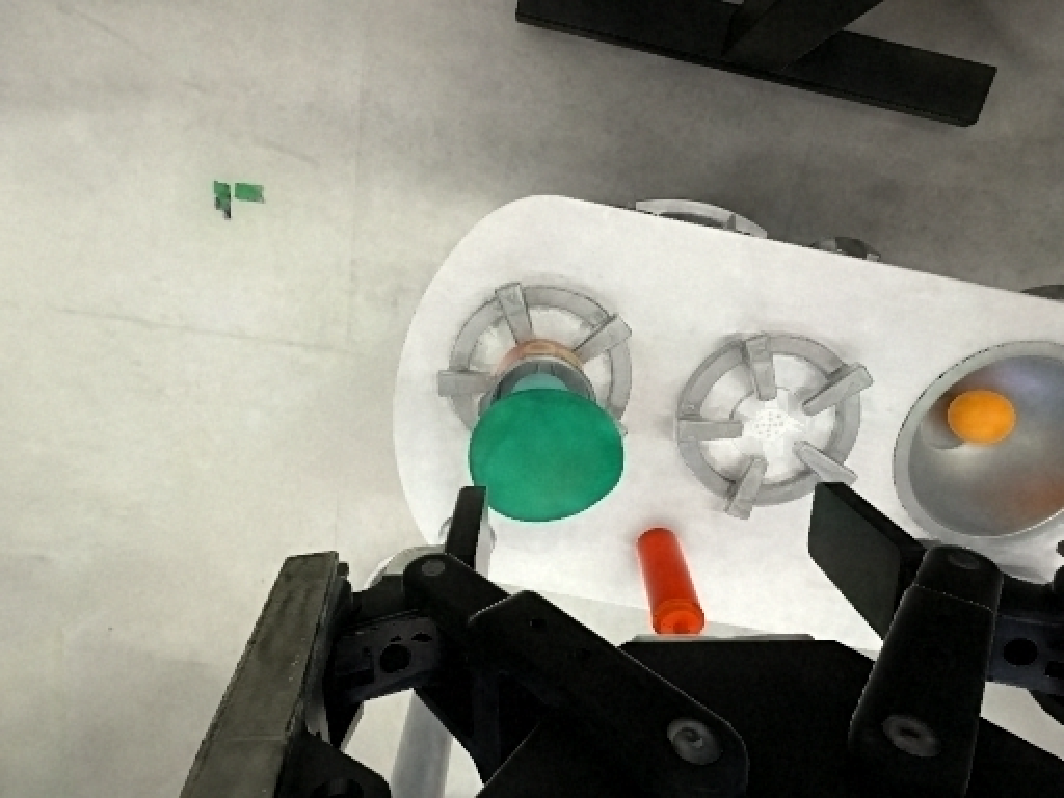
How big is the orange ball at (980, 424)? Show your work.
Actual size ≈ 4.3 cm
Edge pixels: (980, 390), (980, 444)
Size in the image = 444 - 390 = 54 px
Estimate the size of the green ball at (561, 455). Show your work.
Actual size ≈ 6.9 cm
Edge pixels: (468, 455), (625, 455)
Size in the image = 625 - 468 = 157 px
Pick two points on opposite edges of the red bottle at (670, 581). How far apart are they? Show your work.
Actual size ≈ 3.3 cm
Edge pixels: (644, 588), (691, 577)
Size in the image = sqrt((691 - 644)^2 + (588 - 577)^2) = 48 px
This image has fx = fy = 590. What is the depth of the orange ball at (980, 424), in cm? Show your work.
Distance = focal length * actual size / size in the image = 590 * 4.3 / 54 = 47.0 cm
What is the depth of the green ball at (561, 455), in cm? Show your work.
Distance = focal length * actual size / size in the image = 590 * 6.9 / 157 = 25.9 cm
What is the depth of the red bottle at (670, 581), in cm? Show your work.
Distance = focal length * actual size / size in the image = 590 * 3.3 / 48 = 40.6 cm
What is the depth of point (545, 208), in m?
0.396
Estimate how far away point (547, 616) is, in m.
0.090
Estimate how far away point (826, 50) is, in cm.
73.3
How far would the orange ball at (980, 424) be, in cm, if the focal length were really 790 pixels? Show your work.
Distance = focal length * actual size / size in the image = 790 * 4.3 / 54 = 62.9 cm
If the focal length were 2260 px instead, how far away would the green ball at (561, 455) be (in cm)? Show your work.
Distance = focal length * actual size / size in the image = 2260 * 6.9 / 157 = 99.3 cm
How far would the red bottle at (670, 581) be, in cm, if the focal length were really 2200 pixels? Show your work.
Distance = focal length * actual size / size in the image = 2200 * 3.3 / 48 = 151.2 cm
